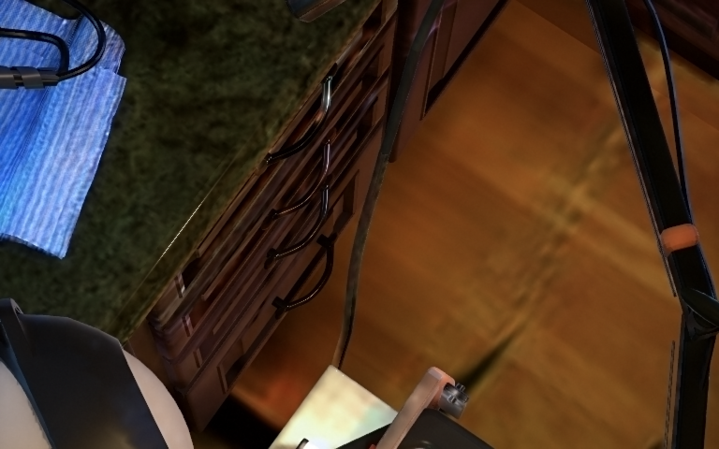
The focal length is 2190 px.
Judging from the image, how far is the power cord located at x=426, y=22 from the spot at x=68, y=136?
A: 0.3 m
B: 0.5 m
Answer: A
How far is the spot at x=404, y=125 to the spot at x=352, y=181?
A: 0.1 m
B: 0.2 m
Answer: A
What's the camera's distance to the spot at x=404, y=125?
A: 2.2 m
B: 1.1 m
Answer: A
